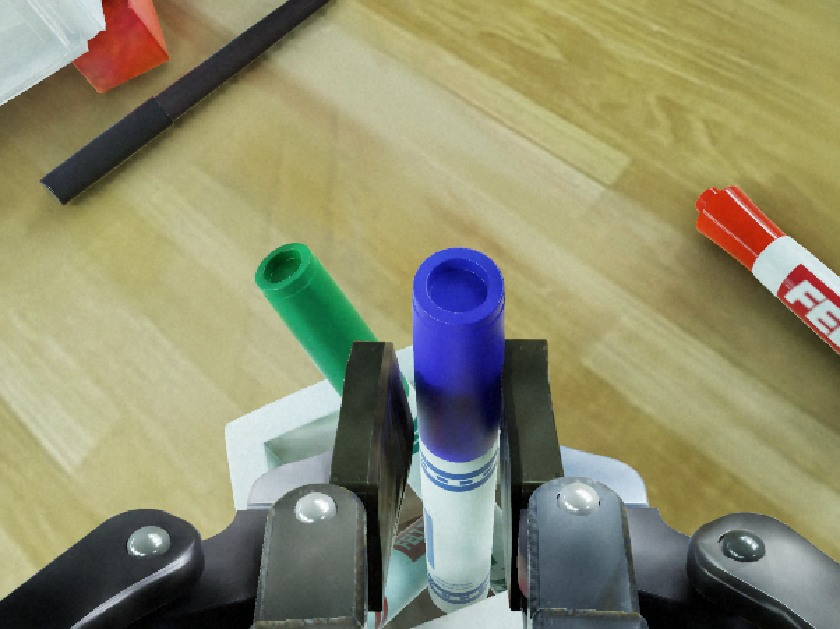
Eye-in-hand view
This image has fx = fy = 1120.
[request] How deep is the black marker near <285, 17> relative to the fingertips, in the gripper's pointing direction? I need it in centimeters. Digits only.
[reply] 28.7
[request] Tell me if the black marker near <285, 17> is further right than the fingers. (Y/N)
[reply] N.
